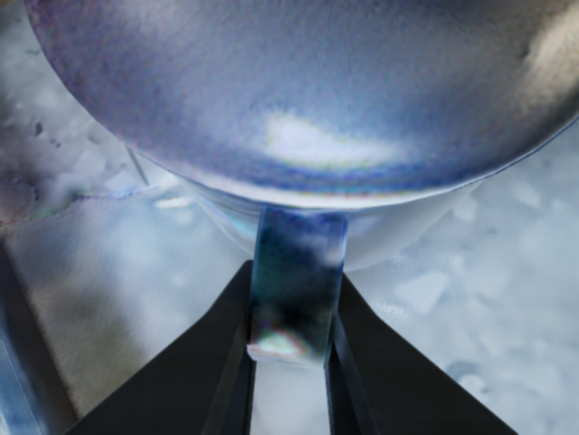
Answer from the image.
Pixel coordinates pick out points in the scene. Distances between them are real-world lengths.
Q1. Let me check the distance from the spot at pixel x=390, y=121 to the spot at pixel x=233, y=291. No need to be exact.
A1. 5 cm

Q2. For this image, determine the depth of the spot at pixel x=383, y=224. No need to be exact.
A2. 11 cm

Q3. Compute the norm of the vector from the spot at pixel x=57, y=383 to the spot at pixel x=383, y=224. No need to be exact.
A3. 16 cm

